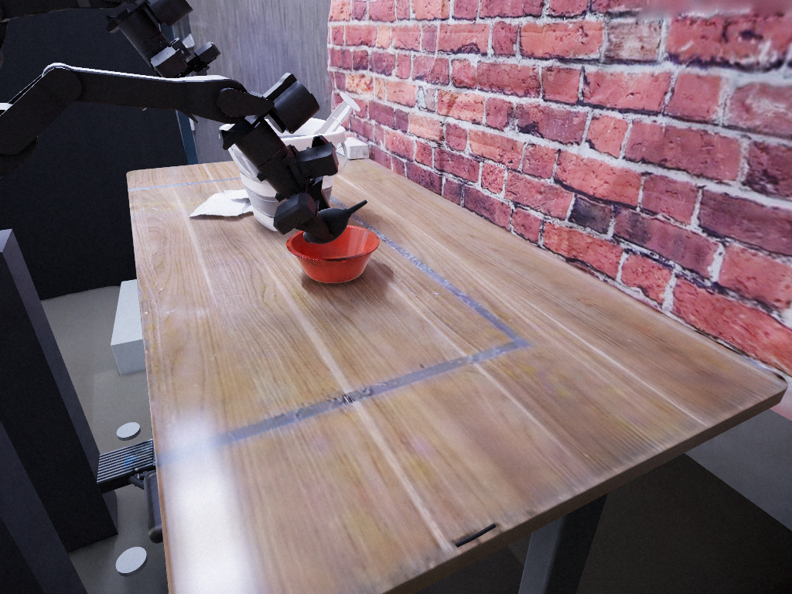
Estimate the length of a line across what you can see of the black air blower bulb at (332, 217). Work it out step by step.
True span ≈ 4.8 cm
Edge pixels: (322, 210), (345, 228)
Span in pixels = √((345 - 322)² + (228 - 210)²) = 29 px
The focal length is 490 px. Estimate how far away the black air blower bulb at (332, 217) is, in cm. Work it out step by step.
Distance = focal length × true span / span in pixels = 490 × 4.8 / 29 = 81.1 cm
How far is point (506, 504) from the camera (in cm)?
46.8
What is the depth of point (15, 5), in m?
0.834
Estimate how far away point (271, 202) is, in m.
1.023
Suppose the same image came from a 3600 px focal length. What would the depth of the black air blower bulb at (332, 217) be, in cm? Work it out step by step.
Distance = focal length × true span / span in pixels = 3600 × 4.8 / 29 = 595.9 cm
